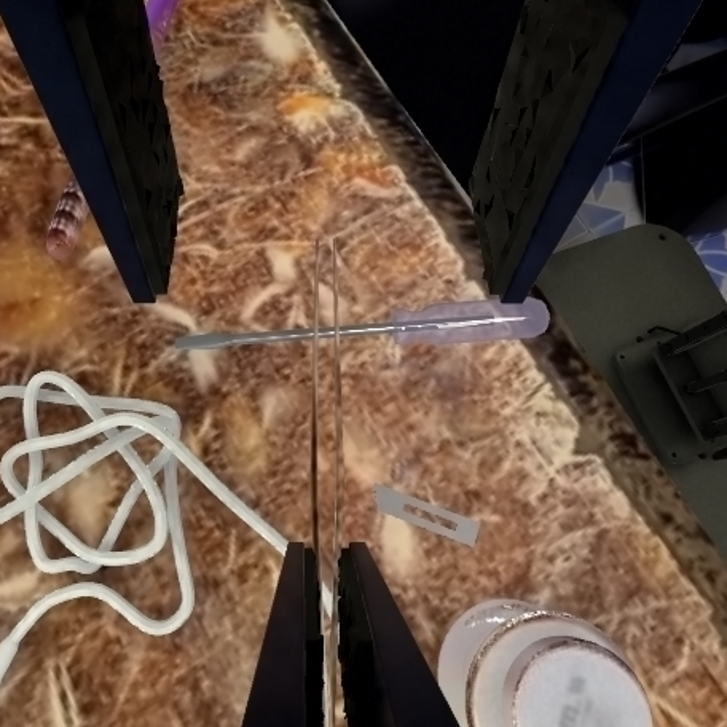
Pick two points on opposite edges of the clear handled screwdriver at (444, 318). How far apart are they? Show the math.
Real size ~ 1.6 cm
Endpoints: (443, 303), (446, 344)
Size in pixels = sqrt((446 - 443)**2 + (344 - 303)**2) = 41 px
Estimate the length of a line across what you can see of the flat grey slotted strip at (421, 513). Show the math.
Real size ~ 4.0 cm
Endpoints: (374, 495), (476, 535)
Size in pixels = sqrt((476 - 374)**2 + (535 - 495)**2) = 110 px
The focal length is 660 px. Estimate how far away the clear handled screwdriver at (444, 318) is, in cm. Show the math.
Distance from the camera = focal length * real size / size in pixels = 660 * 1.6 / 41 = 25.8 cm
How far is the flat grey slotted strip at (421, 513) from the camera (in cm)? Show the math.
Distance from the camera = focal length * real size / size in pixels = 660 * 4.0 / 110 = 24.0 cm
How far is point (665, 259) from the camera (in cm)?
101.2
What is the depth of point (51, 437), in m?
0.232
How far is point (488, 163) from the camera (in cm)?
10.9
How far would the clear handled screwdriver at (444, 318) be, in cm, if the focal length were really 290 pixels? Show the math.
Distance from the camera = focal length * real size / size in pixels = 290 * 1.6 / 41 = 11.3 cm
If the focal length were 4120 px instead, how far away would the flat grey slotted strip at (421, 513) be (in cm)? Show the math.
Distance from the camera = focal length * real size / size in pixels = 4120 * 4.0 / 110 = 149.8 cm
